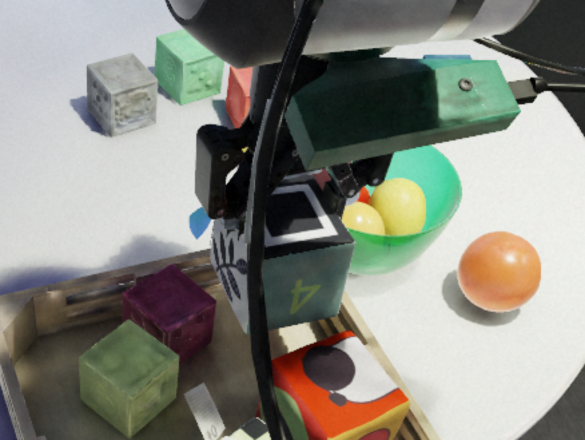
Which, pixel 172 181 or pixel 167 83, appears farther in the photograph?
pixel 167 83

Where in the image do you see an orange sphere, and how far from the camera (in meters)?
[496,270], 0.775 meters

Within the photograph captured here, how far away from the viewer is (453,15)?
404mm

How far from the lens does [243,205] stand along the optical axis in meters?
0.603

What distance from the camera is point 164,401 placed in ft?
2.241

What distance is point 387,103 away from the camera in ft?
1.620

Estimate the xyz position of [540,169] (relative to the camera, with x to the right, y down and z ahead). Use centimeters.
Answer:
(26.4, -5.2, 98.7)

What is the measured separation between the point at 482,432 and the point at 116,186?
16.25 inches

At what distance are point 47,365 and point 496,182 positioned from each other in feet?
1.666

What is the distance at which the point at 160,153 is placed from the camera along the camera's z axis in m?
0.916

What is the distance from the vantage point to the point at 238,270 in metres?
0.638

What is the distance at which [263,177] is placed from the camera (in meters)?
0.313

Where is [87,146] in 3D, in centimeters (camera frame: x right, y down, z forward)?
(-20.7, -7.3, 90.8)

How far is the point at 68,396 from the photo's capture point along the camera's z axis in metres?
0.680

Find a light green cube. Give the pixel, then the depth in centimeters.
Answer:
(139, 389), 63.0 centimeters

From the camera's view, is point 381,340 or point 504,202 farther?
point 504,202

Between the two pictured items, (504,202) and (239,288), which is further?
(504,202)

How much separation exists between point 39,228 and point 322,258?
313 millimetres

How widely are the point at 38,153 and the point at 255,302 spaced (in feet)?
2.090

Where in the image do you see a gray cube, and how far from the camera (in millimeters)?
(122, 94), 898 millimeters
